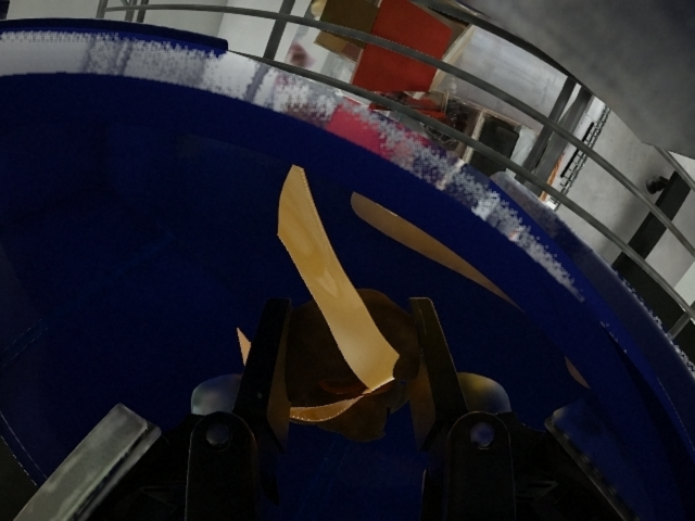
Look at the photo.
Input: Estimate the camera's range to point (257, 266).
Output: Point (257, 266) has a depth from the camera of 5.2 in.
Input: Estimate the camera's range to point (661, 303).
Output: Point (661, 303) has a depth from the camera of 16.2 in.
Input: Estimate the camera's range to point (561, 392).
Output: Point (561, 392) has a depth from the camera of 4.2 in.
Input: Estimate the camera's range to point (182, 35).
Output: Point (182, 35) has a depth from the camera of 2.8 in.
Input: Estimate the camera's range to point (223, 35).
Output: Point (223, 35) has a depth from the camera of 30.7 in.
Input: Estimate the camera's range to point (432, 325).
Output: Point (432, 325) has a depth from the camera of 2.9 in.
